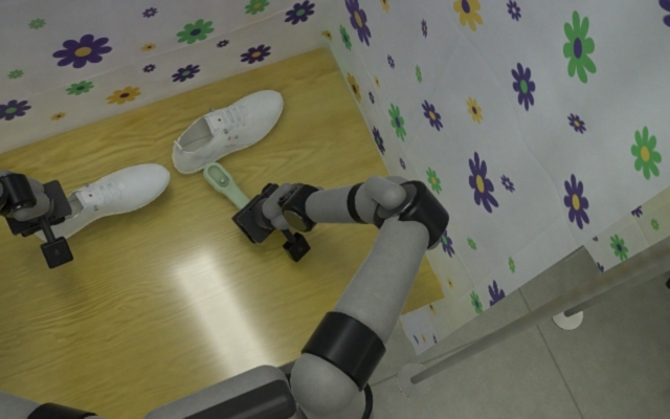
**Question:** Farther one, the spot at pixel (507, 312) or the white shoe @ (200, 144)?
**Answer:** The spot at pixel (507, 312)

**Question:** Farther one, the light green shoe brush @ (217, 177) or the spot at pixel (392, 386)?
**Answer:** The spot at pixel (392, 386)

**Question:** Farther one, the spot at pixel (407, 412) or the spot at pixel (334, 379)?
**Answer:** The spot at pixel (407, 412)

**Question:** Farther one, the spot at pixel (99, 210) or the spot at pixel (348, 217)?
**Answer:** The spot at pixel (99, 210)

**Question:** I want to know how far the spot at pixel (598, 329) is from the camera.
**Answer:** About 229 centimeters

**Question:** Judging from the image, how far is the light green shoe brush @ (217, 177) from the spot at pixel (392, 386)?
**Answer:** About 97 centimeters

